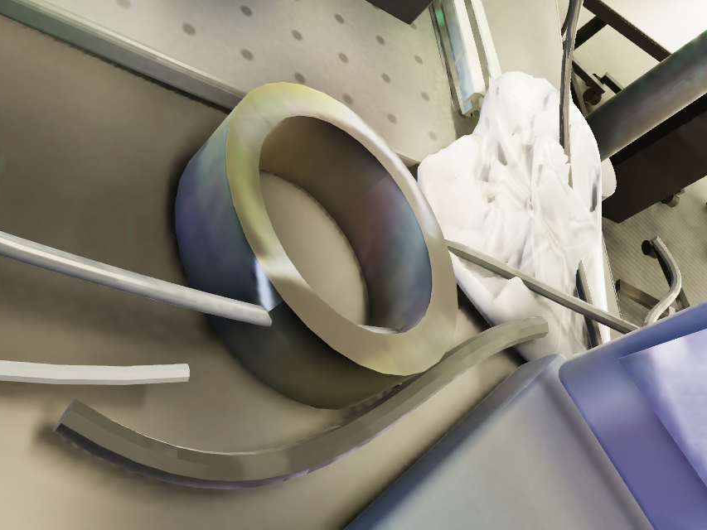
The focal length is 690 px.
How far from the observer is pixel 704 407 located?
0.234 meters

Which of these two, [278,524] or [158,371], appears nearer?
[158,371]

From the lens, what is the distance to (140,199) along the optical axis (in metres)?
0.232

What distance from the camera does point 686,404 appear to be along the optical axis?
23.7 centimetres

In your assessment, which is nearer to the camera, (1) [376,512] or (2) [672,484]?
(1) [376,512]

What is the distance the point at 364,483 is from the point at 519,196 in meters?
0.159

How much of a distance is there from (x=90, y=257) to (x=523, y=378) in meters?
0.169

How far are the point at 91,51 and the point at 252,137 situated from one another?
0.236 ft

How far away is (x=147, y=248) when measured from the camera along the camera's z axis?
22.6 cm

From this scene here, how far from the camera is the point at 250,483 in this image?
19.2 cm

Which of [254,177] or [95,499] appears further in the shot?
[254,177]

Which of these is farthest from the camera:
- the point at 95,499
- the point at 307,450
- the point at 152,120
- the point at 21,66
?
the point at 152,120

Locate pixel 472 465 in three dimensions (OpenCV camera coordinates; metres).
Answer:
(0.039, 0.067, 0.231)

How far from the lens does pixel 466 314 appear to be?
0.311m

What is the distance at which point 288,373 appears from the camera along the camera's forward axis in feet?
0.728

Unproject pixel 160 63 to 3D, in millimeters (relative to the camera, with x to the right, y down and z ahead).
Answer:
(-70, -73, 250)

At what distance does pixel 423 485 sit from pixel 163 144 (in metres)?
0.148

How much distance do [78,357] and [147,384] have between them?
0.070ft

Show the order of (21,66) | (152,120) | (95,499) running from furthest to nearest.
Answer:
1. (152,120)
2. (21,66)
3. (95,499)

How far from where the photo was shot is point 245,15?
28.6 centimetres

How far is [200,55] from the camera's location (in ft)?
0.851

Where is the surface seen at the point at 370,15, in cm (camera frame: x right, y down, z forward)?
(0.8, -12.4, 34.6)

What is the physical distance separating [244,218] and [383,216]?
2.99 inches
